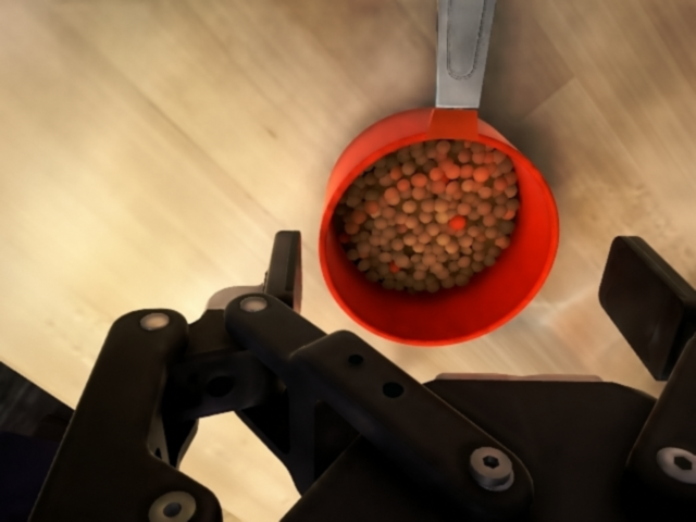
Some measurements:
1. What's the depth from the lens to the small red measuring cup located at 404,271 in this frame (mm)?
210 mm.
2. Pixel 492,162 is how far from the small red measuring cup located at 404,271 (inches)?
My estimate is 2.0 in.
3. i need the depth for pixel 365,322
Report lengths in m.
0.186 m from the camera.
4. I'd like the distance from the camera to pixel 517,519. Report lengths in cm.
7.1 cm.
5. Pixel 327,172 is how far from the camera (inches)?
Around 7.8 in.
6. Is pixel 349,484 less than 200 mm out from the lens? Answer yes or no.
yes
